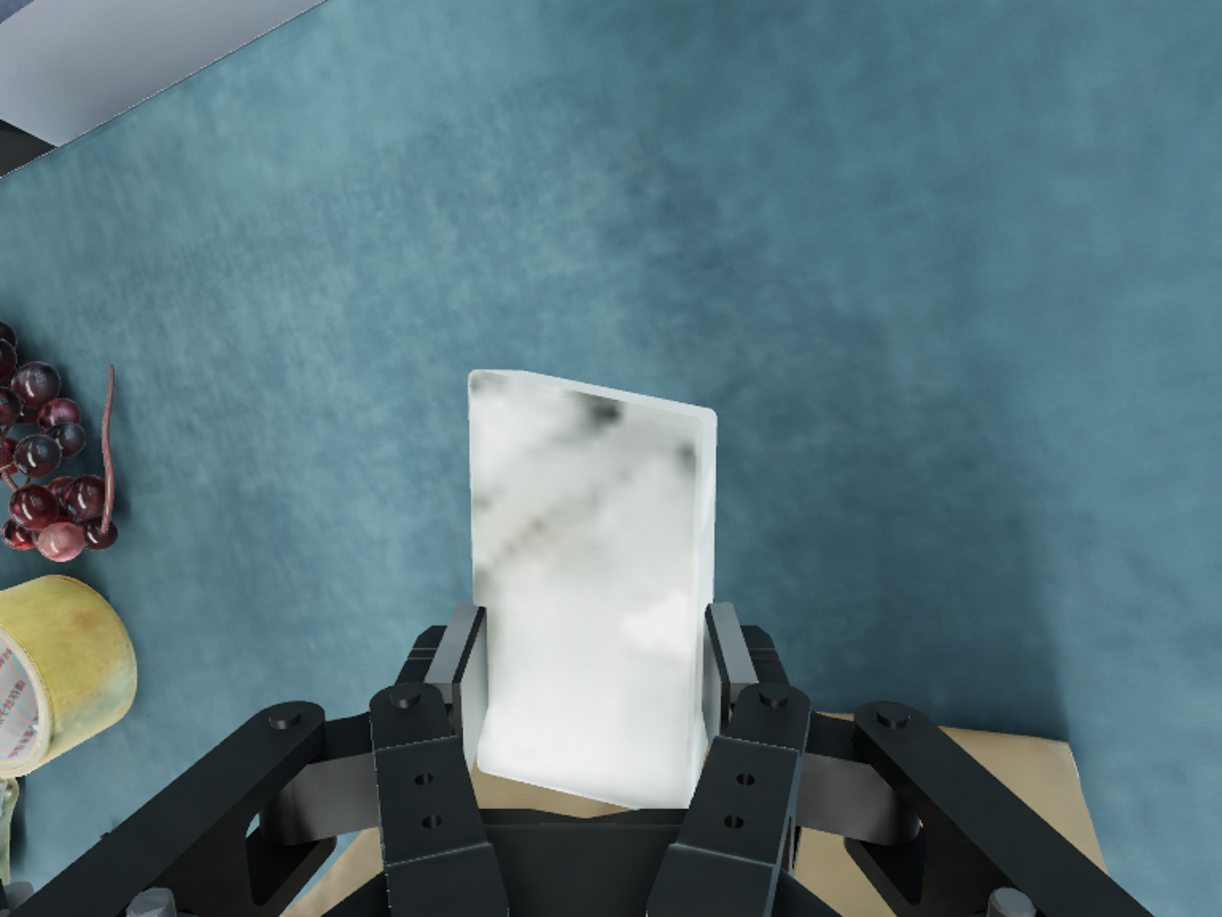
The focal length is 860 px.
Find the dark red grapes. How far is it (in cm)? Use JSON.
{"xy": [51, 518], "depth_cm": 41.8}
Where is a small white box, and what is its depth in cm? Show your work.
Location: (562, 596)
Endpoints: (591, 385), (591, 798)
Size in the image = 798 - 385 = 413 px
True size ≈ 8.7 cm
Distance from the camera = focal length × true size / size in the image = 860 × 8.7 / 413 = 18.1 cm
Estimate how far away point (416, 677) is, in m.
0.162
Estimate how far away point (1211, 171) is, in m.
0.272
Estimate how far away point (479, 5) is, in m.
0.335
